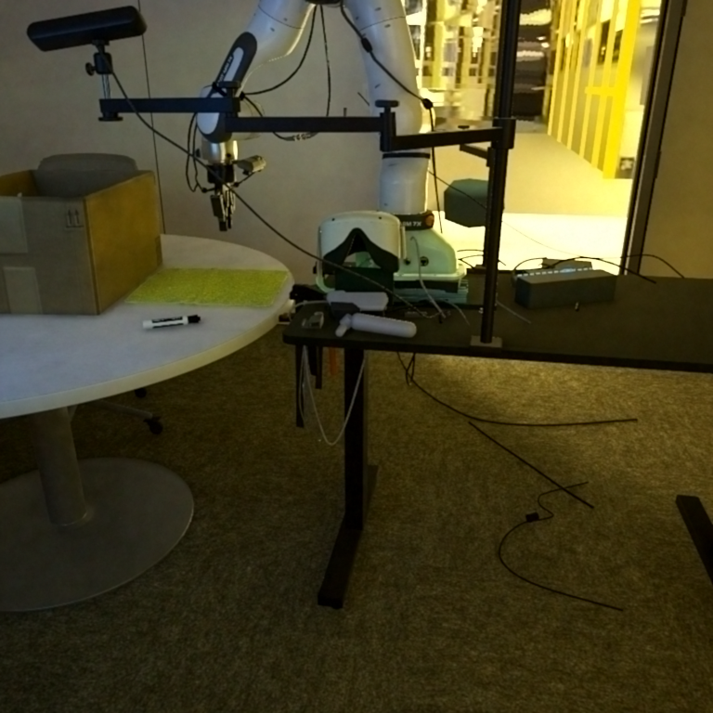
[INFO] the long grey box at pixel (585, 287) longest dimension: 24 cm
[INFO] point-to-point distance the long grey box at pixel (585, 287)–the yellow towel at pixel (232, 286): 86 cm
